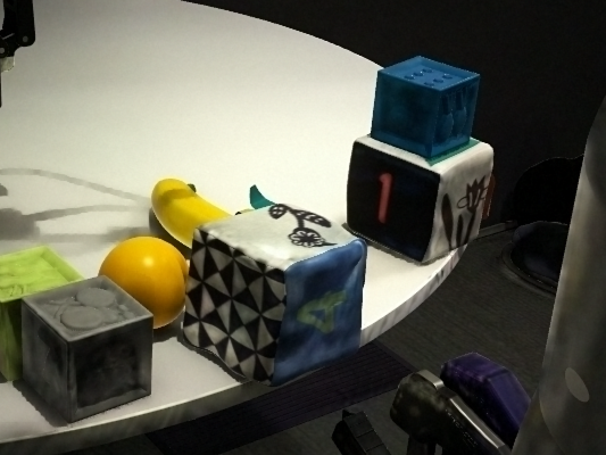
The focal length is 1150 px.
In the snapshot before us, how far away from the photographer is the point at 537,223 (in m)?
2.561

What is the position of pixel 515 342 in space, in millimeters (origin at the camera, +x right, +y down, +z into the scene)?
(413, 224, 2218)

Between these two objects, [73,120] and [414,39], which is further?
[414,39]

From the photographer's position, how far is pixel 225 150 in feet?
3.306

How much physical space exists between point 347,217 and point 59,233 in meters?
0.214

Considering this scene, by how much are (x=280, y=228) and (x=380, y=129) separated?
0.609 ft

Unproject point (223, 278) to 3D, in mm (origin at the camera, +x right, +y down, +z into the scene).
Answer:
(-47, 30, 676)

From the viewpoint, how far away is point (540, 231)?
251.9 cm

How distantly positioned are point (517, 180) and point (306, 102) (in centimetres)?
151.8

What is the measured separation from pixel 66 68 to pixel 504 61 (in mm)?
1430

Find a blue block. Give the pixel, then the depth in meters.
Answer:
(425, 94), 0.806 meters

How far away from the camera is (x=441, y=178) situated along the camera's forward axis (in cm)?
80.6

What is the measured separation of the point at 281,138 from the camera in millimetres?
1046

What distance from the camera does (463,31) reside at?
2.303 meters

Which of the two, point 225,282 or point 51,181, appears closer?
point 225,282

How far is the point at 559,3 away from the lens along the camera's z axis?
8.084 ft

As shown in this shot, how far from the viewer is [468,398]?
1.912 feet

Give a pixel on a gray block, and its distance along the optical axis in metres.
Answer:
[111,337], 0.629 metres

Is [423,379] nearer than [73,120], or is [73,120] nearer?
[423,379]
